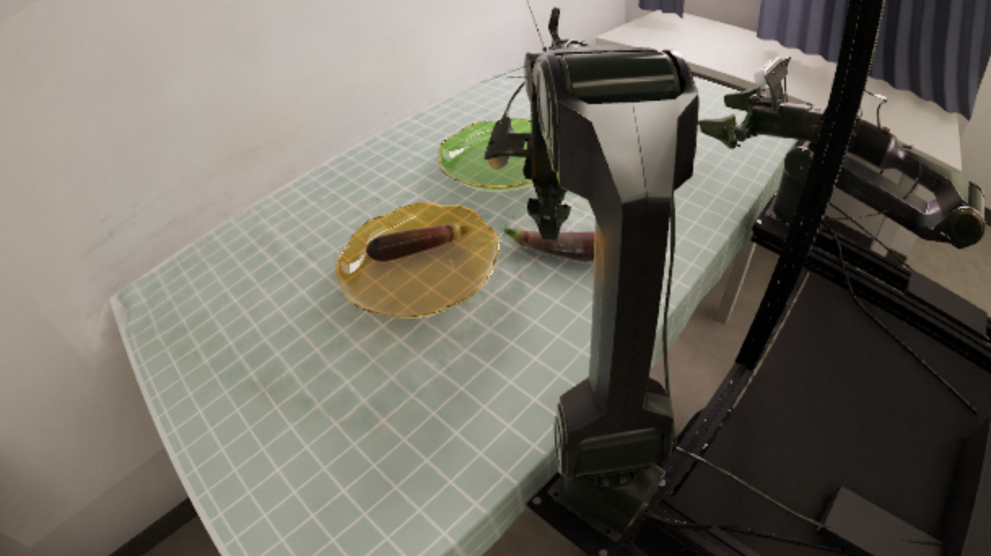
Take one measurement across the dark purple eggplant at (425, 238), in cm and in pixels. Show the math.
Real size: about 16.8 cm
Edge pixels: (366, 253), (471, 227)
Size in pixels = sqrt((471 - 366)^2 + (253 - 227)^2) = 108 px
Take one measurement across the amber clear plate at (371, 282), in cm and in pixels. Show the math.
Real size: about 24.5 cm
Edge pixels: (343, 292), (492, 229)
Size in pixels = sqrt((492 - 343)^2 + (292 - 229)^2) = 162 px
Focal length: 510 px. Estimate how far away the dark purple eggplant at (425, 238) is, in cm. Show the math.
Depth = focal length * real size / size in pixels = 510 * 16.8 / 108 = 79.3 cm
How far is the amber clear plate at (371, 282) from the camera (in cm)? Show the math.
Depth = focal length * real size / size in pixels = 510 * 24.5 / 162 = 77.1 cm
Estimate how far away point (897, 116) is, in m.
1.055
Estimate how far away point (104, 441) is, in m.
0.901
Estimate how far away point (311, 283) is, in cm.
78.0
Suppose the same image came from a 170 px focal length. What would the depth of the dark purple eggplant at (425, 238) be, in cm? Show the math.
Depth = focal length * real size / size in pixels = 170 * 16.8 / 108 = 26.4 cm
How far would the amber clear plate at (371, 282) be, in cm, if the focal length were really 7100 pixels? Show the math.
Depth = focal length * real size / size in pixels = 7100 * 24.5 / 162 = 1073.8 cm
